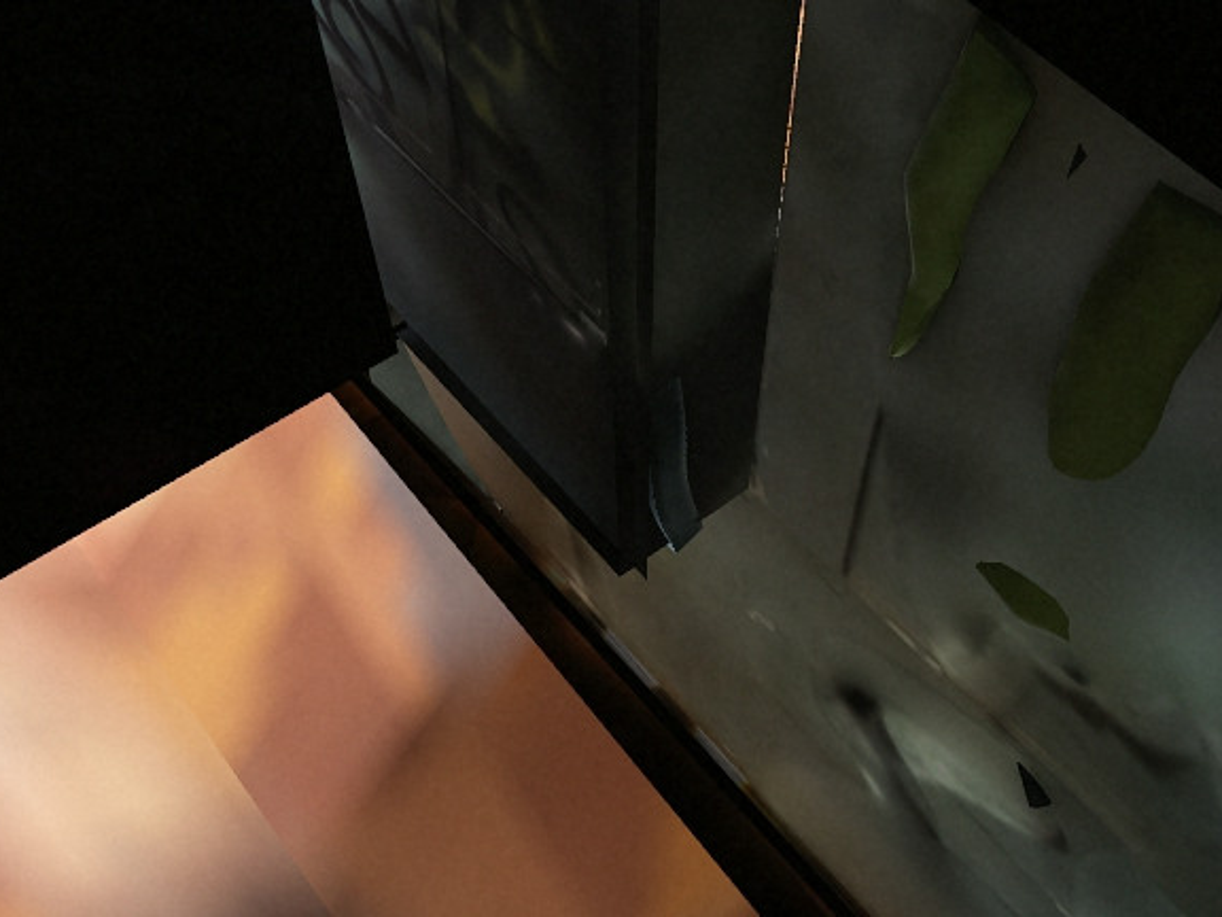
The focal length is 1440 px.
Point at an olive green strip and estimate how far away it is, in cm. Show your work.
Position in the image: (1095, 429)
Opposite edges: (1078, 305), (1183, 368)
Size in the image = √((1183 - 1078)² + (368 - 305)²) = 122 px
True size ≈ 7.2 cm
Depth = focal length · true size / size in the image = 1440 · 7.2 / 122 = 85.0 cm
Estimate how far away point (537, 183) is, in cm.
103.8
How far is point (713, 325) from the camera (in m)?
1.120
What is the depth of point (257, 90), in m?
1.135
